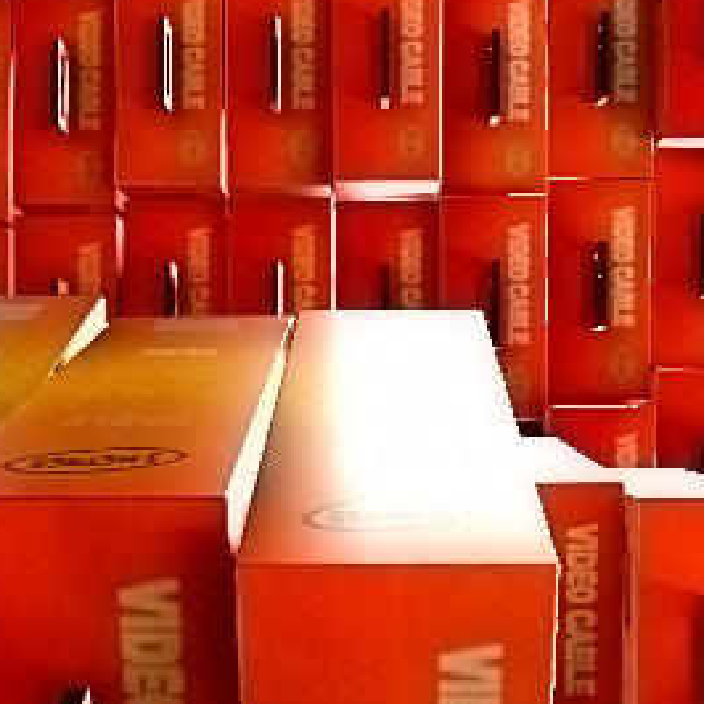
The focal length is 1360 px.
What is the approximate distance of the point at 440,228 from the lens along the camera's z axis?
618 mm

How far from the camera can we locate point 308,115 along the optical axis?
60.2 centimetres

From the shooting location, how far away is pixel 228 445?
0.734 ft

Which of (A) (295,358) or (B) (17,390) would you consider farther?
(A) (295,358)

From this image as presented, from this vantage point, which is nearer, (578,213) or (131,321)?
(131,321)

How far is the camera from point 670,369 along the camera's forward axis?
60.5cm

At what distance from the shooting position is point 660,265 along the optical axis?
60.8 cm

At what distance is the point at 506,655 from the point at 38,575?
0.229 ft

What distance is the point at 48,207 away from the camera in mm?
612

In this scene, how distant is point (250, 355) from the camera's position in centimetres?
29.9

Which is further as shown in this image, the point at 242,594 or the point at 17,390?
the point at 17,390

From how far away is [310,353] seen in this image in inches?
11.88

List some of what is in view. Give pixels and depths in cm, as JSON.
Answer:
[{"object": "video cable box", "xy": [692, 562], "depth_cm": 38.6}]

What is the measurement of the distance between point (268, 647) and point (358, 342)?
12.6 centimetres

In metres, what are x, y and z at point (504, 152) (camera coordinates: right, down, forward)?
(0.067, -0.087, 0.612)

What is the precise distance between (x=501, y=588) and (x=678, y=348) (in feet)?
1.427

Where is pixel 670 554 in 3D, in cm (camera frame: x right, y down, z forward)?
(9.2, 5.8, 38.6)

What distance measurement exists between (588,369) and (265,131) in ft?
0.576
